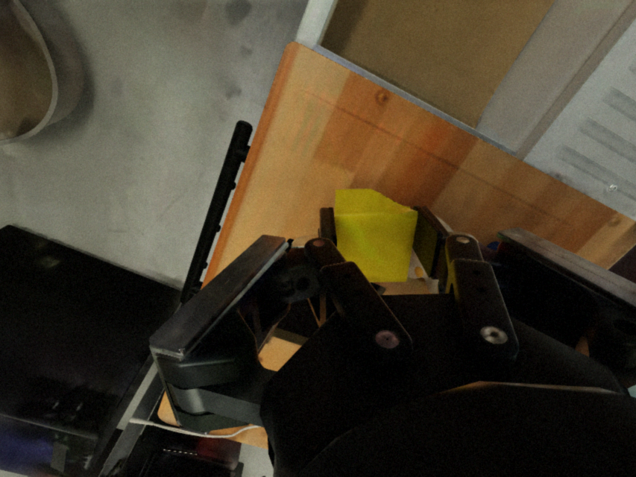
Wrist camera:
[INFO] range to the point at (301, 428): 2.5 in
[INFO] range to the point at (374, 95): 7.5 in
[INFO] range to the black bar handle at (218, 198): 11.4 in
[INFO] range to the point at (603, 334): 3.2 in
[INFO] range to the point at (9, 373): 25.5 in
[INFO] range to the point at (291, 127): 7.9 in
[INFO] sensor-to-point at (430, 54) distance: 10.0 in
